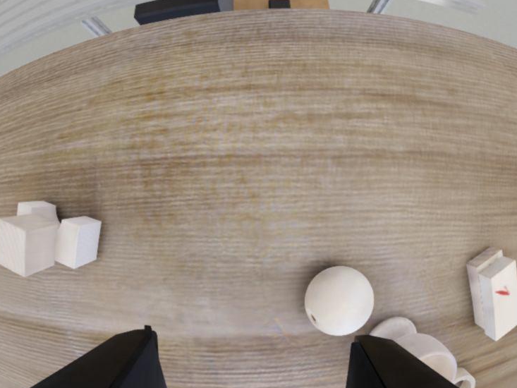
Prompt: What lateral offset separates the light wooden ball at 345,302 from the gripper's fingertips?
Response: 4.6 centimeters right, roughly.

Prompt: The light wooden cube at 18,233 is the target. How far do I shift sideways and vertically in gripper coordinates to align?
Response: To line the gripper up with the light wooden cube at 18,233 in its own frame, it should move 13.5 centimeters left and 2.8 centimeters up.

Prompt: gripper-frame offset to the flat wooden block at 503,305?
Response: Move the gripper 18.2 centimeters right, 3.1 centimeters down and 8.1 centimeters forward.

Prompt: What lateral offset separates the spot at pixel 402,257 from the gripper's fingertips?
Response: 10.0 centimeters right, roughly.

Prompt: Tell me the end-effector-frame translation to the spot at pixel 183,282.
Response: In the end effector's own frame, reaching the spot at pixel 183,282 takes a move of 5.1 centimeters left, 1.1 centimeters down and 11.4 centimeters forward.

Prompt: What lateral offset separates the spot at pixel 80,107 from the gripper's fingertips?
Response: 13.4 centimeters left, roughly.

